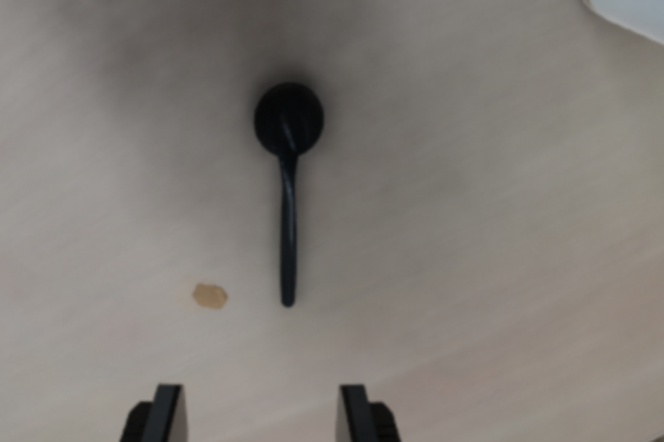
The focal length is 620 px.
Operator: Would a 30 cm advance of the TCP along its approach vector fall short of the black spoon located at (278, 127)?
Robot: No.
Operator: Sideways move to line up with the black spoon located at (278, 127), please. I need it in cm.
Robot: 0.6 to the right
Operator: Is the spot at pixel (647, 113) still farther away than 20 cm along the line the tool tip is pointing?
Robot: No.
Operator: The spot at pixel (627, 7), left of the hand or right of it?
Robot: right
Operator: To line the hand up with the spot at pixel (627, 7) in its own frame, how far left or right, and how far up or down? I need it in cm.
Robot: 13.5 to the right, then 11.9 up
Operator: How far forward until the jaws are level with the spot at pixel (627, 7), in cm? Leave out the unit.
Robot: 7.5
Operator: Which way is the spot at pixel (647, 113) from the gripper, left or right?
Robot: right
